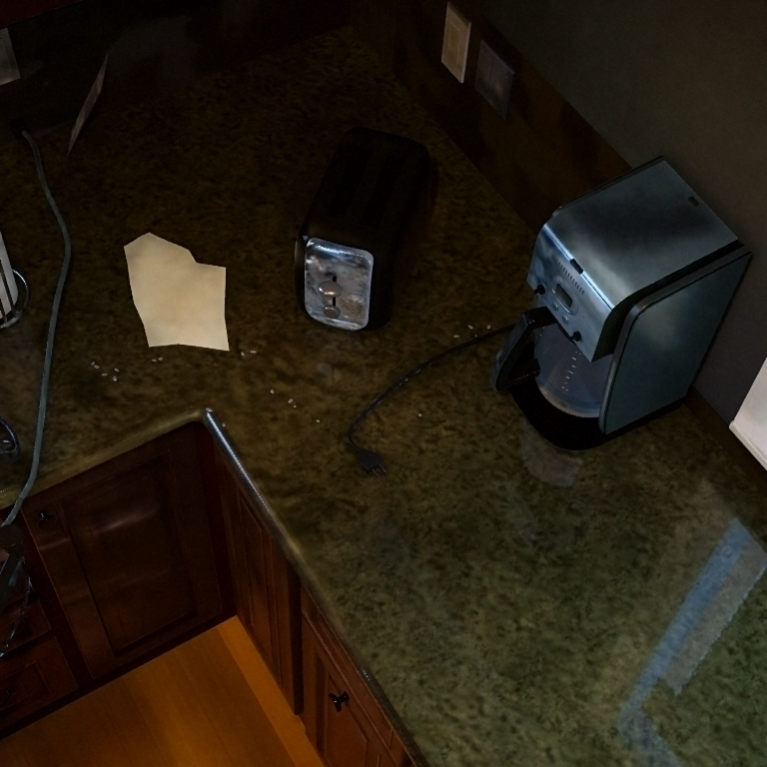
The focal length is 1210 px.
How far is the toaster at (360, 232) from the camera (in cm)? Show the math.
Real size ≈ 31.2 cm
Opposite edges: (326, 324), (397, 134)
Size in the image = √((397 − 326)² + (324 − 134)²) = 203 px
Depth = focal length × real size ÷ size in the image = 1210 × 31.2 ÷ 203 = 186.0 cm
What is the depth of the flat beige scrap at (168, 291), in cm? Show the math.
Real size ≈ 14.3 cm
Opposite edges: (131, 293), (224, 290)
Size in the image = √((224 − 131)² + (293 − 290)²) = 93 px
Depth = focal length × real size ÷ size in the image = 1210 × 14.3 ÷ 93 = 186.1 cm
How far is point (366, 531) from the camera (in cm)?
167.2
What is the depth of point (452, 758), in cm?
150.0
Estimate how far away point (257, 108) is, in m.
2.13
